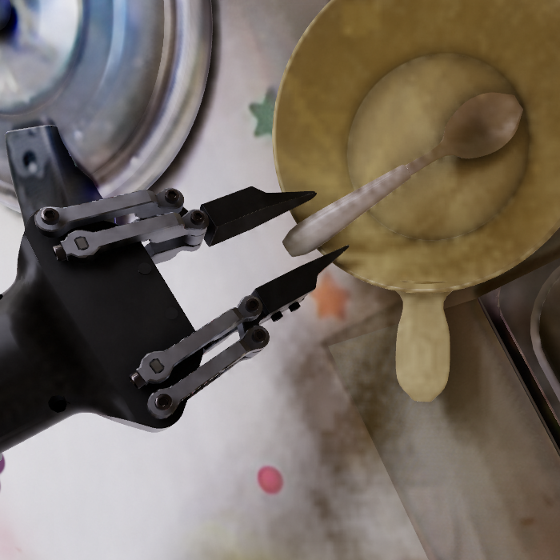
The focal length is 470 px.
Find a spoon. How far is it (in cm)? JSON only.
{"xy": [489, 130], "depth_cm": 25.5}
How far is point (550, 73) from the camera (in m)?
0.228
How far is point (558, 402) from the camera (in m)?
0.307
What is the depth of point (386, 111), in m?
0.274
